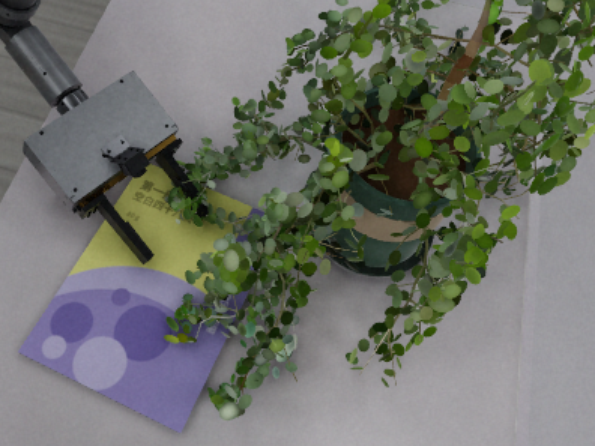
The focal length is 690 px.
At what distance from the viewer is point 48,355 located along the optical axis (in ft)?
2.207

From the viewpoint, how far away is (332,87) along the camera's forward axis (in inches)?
23.34

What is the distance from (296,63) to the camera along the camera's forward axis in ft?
2.377

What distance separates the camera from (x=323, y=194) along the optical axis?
638 millimetres

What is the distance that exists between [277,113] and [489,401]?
405 millimetres

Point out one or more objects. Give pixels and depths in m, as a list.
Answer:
- green potted plant (376,141): 0.601 m

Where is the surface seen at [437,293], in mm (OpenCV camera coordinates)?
(108, 54, 551)

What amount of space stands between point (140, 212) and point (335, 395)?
28.6 centimetres

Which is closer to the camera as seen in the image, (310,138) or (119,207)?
(310,138)

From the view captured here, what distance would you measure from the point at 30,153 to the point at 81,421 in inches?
10.64

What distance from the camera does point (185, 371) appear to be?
0.685 meters

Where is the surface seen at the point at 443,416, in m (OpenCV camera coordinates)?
(0.143, 0.190, 0.708)

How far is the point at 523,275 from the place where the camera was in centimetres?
79.5

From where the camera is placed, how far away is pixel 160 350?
691 mm

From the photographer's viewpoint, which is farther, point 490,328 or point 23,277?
point 490,328

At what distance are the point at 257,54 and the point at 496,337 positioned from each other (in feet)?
1.487

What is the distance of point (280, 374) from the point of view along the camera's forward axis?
703mm
